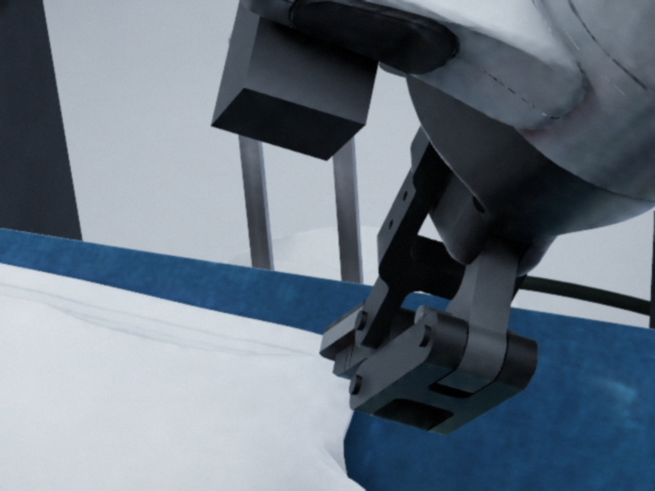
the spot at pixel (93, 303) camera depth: 0.997 m
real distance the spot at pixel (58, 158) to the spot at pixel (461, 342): 0.839 m
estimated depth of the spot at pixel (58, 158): 1.331 m
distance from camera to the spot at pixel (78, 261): 1.020 m
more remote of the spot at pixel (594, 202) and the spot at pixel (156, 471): the spot at pixel (156, 471)
